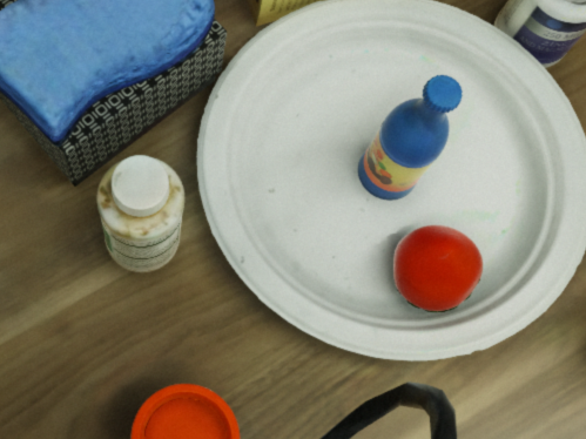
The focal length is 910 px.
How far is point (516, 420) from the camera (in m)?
0.48
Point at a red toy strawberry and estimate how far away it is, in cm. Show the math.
Pixel: (452, 259)
Opposite edges: (393, 268), (482, 268)
Apparent size = 482 − 393 = 89 px
True size ≈ 4.5 cm
Depth = focal length × true size ÷ apparent size = 910 × 4.5 ÷ 89 = 46.0 cm
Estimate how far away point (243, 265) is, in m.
0.48
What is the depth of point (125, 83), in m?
0.46
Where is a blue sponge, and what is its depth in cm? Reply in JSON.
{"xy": [91, 49], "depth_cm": 45.1}
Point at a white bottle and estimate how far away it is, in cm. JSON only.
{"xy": [563, 22], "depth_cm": 49.2}
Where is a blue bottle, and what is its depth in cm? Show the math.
Pixel: (404, 129)
Opposite edges: (386, 117), (438, 155)
Apparent size = √((438 − 386)² + (155 − 117)²) = 64 px
True size ≈ 3.2 cm
Depth = focal length × true size ÷ apparent size = 910 × 3.2 ÷ 64 = 45.5 cm
